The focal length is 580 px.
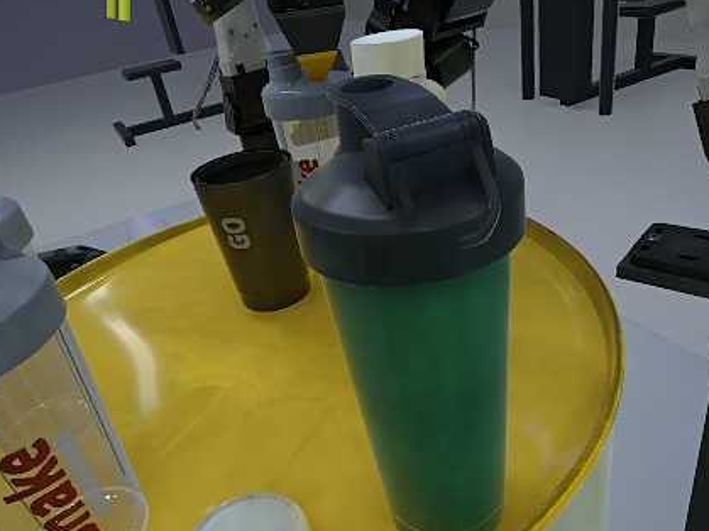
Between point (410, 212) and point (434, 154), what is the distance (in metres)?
0.02

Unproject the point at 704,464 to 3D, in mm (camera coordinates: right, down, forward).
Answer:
(341, 194, 541)

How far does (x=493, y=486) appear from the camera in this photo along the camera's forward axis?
283mm

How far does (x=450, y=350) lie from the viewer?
225 mm

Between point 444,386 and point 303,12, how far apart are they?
371mm

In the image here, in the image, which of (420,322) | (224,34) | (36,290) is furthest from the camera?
(224,34)

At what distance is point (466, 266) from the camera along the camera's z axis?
0.20 metres

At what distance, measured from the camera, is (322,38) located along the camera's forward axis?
0.50m

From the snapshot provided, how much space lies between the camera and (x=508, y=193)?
0.671 feet

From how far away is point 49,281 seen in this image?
27.9 cm

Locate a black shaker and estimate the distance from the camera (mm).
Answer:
[237, 180], 554 mm

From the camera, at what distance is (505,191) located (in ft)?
0.67

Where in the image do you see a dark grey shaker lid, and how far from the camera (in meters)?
(383, 227), 0.195 meters

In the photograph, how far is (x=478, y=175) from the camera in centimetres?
20.0

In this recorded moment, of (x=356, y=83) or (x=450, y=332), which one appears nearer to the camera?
(x=450, y=332)

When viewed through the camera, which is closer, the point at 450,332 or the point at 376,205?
the point at 376,205

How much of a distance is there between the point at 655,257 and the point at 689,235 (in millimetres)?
50

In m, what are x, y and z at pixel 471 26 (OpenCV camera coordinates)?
(0.123, -0.251, 0.602)
